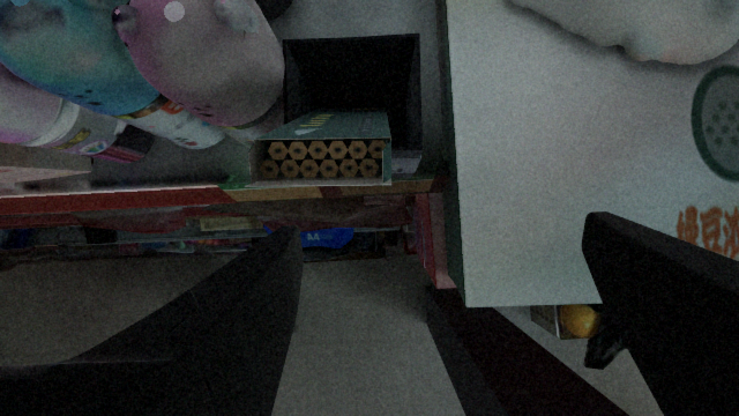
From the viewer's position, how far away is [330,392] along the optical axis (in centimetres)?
167.7

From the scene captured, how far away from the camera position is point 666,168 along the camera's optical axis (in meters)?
0.283

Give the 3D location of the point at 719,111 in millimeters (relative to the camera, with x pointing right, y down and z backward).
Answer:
(214, -59, -282)

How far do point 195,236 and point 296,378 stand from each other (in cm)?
75.3

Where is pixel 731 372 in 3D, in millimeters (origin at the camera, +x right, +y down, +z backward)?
(54, 25, -69)

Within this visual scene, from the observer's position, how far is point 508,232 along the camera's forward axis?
28.8cm

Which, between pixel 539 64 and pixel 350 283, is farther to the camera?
pixel 350 283

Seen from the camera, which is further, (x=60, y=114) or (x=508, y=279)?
(x=508, y=279)

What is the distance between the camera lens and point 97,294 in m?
1.711

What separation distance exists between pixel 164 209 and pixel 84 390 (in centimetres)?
62.6

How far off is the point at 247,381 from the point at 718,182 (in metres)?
0.312

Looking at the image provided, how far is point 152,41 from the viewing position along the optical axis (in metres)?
0.178

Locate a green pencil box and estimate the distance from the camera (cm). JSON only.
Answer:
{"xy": [318, 156], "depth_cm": 16.6}

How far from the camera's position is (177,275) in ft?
5.591

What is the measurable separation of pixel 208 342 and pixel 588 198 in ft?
0.894

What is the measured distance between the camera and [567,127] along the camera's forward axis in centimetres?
28.6

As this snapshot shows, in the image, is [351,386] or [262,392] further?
[351,386]

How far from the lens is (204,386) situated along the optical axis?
65 mm
